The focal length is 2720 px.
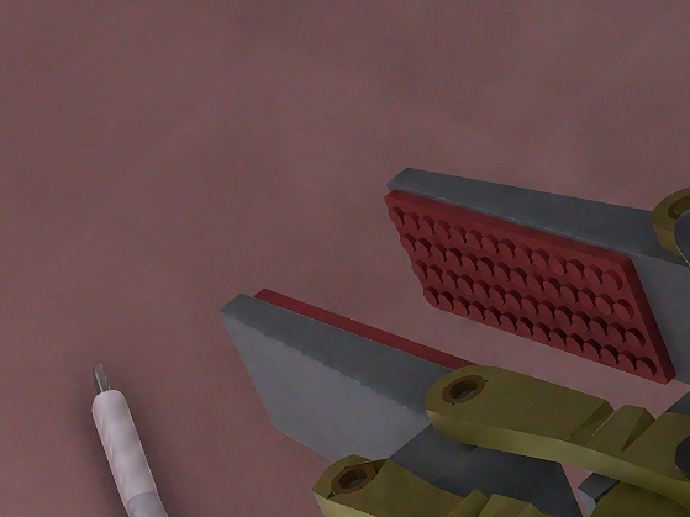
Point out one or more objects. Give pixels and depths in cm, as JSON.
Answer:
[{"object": "white cable plug", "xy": [149, 510], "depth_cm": 46.1}]

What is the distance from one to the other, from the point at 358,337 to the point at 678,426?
0.226 feet

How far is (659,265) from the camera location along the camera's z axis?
372mm

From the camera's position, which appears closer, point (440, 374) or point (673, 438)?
point (673, 438)

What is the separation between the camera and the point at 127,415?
469 millimetres

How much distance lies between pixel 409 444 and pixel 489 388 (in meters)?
0.014

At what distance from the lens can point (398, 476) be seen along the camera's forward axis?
34.3 centimetres

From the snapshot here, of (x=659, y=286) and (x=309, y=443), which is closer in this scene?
(x=659, y=286)

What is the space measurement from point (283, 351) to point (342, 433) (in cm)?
1.5

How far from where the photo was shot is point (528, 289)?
15.80 inches

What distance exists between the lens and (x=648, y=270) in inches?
14.77

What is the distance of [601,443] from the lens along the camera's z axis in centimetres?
33.1

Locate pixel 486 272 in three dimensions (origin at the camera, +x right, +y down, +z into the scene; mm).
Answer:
(21, 2, 406)

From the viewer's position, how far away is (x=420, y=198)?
0.415 meters

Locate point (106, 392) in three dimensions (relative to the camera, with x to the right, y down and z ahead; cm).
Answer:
(-4.1, 2.3, 47.0)

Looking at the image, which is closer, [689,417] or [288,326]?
[689,417]

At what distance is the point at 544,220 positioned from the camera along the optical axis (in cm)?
39.2

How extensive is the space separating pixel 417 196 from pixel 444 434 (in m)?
0.071
